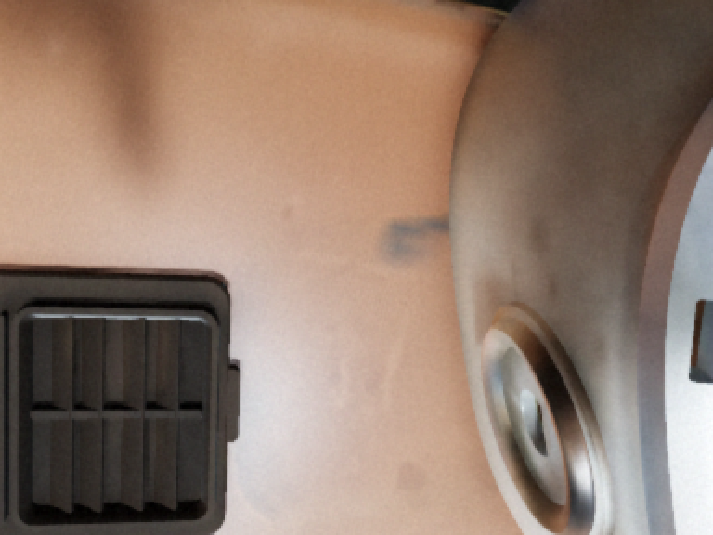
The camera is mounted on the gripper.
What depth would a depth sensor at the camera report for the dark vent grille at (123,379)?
18.8 cm.

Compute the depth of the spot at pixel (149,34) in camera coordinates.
16.6 cm.

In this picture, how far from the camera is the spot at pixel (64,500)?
19.2 cm.

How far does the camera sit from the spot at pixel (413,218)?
19.3 cm.

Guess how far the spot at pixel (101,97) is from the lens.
16.8 cm.

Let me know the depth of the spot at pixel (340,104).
18.1 cm.

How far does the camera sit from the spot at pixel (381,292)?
19.7 cm.

